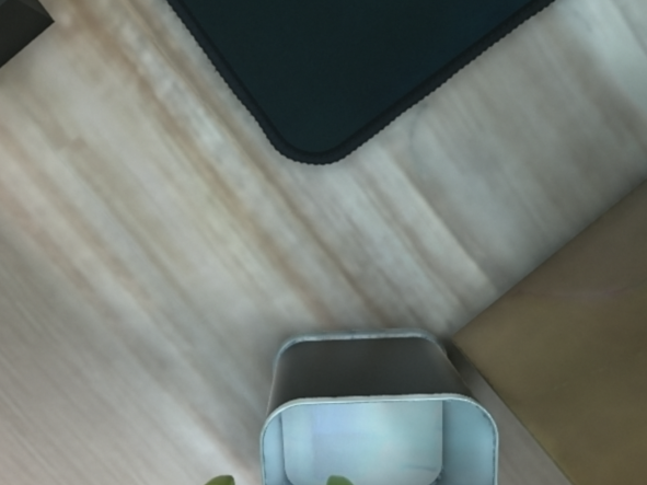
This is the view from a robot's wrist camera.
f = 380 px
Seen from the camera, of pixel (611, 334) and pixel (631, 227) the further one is pixel (631, 227).
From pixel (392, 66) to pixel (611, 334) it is ten centimetres.
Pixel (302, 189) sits thirteen centimetres from the camera.
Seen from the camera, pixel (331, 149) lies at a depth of twelve centimetres.
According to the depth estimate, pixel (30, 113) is twelve centimetres from the camera.
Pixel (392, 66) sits twelve centimetres from the camera.
